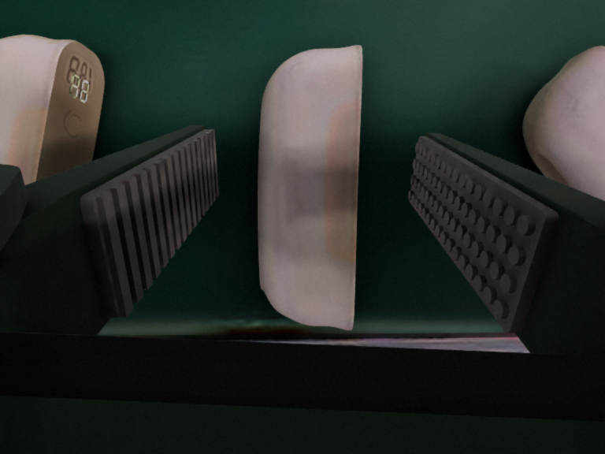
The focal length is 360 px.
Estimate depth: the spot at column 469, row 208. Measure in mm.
74
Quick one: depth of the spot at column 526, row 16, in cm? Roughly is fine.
16
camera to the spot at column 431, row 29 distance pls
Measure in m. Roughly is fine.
0.16
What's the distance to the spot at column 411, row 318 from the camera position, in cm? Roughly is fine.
17
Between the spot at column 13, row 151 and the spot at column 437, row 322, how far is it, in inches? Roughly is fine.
7
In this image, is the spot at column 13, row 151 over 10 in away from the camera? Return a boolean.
false
